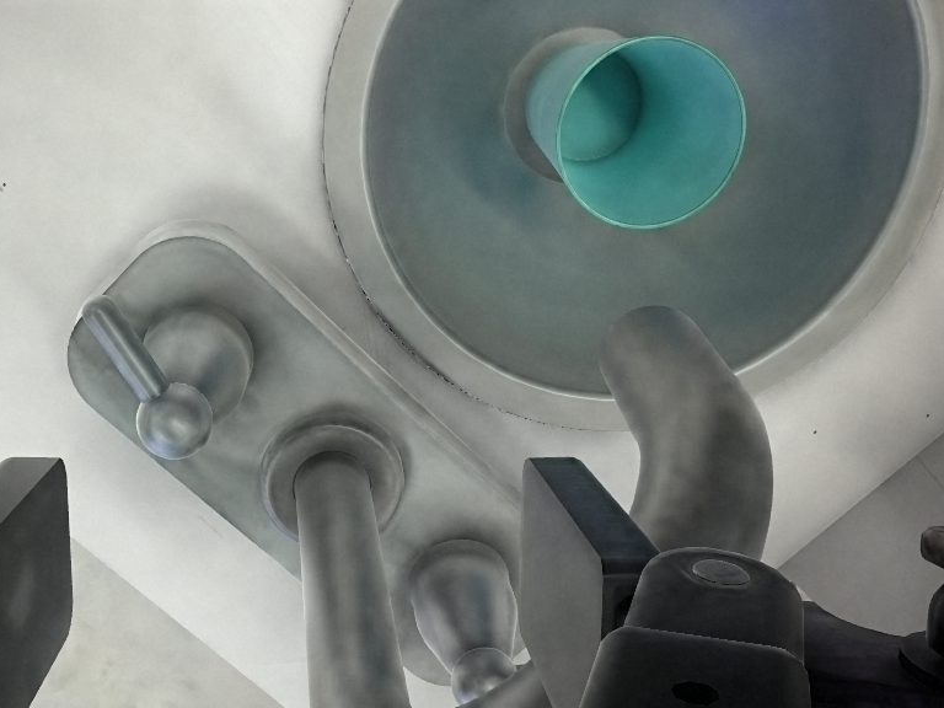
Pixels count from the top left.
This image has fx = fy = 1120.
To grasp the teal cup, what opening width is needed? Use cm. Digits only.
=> 5.7
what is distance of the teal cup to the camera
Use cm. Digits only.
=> 34.5
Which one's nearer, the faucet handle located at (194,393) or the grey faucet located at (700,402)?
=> grey faucet
